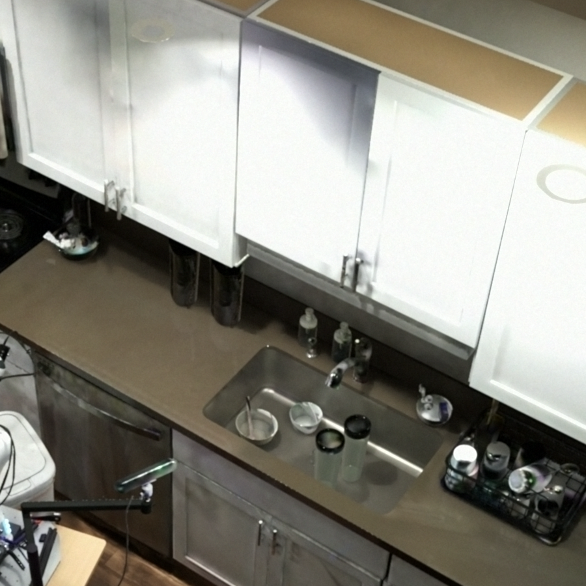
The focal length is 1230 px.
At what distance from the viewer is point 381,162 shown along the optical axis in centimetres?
334.1

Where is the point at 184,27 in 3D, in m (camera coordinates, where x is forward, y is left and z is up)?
(3.480, 0.307, 0.753)

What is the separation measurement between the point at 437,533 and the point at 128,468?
1219 millimetres

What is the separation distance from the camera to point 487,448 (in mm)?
3900

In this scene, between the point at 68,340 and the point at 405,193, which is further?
the point at 68,340

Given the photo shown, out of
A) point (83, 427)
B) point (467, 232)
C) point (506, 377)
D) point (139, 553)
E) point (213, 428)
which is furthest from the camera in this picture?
point (139, 553)

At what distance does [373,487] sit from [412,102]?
5.054ft

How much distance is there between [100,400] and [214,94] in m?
1.265

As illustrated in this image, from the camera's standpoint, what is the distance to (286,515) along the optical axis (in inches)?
158.05

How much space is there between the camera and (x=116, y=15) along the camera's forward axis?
3.606m

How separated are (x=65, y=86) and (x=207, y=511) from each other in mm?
1532

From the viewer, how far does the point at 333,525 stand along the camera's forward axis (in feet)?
12.781

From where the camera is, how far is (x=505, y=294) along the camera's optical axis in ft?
11.015

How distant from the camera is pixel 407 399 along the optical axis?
13.766 feet

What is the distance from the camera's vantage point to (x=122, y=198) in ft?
13.387

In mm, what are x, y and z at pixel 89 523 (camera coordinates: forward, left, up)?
(4854, 802, -907)

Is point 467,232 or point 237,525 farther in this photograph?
point 237,525
